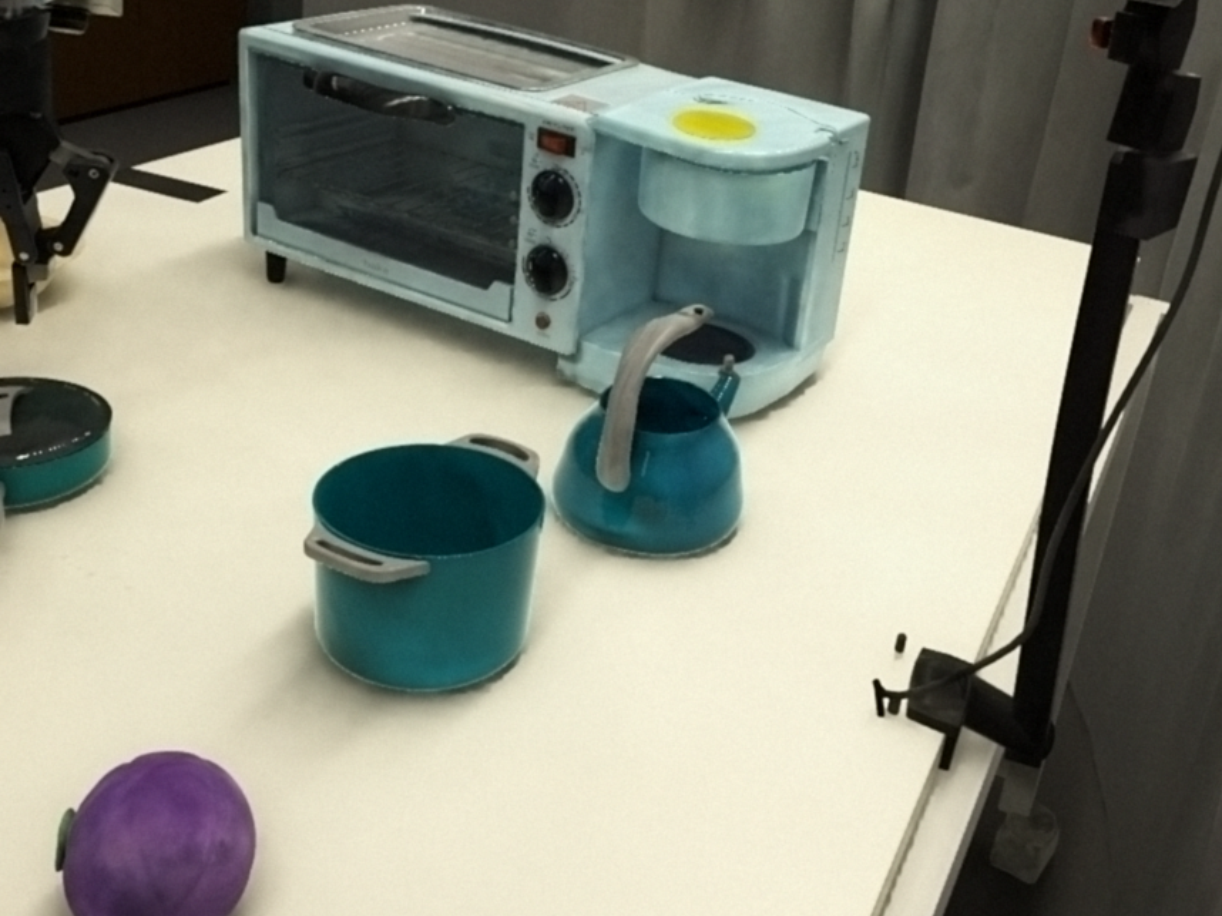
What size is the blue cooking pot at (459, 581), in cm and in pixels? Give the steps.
Physical size ≈ 10.9 cm
Edges: (314, 581), (539, 549)
Size in pixels = √((539 − 314)² + (581 − 549)²) = 227 px
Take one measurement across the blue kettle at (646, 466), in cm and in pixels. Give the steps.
Physical size ≈ 13.5 cm
Edges: (643, 325), (649, 553)
Size in pixels = √((649 − 643)² + (553 − 325)²) = 228 px
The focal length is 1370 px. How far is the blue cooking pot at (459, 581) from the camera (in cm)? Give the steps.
Depth = focal length × physical size ÷ size in pixels = 1370 × 10.9 ÷ 227 = 65.8 cm
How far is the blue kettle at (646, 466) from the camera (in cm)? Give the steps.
Depth = focal length × physical size ÷ size in pixels = 1370 × 13.5 ÷ 228 = 81.1 cm
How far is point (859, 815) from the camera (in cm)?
63.4
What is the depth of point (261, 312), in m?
1.055
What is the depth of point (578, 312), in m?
0.973
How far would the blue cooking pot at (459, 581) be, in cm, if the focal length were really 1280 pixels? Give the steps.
Depth = focal length × physical size ÷ size in pixels = 1280 × 10.9 ÷ 227 = 61.5 cm
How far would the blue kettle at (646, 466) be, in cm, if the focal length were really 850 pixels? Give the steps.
Depth = focal length × physical size ÷ size in pixels = 850 × 13.5 ÷ 228 = 50.3 cm
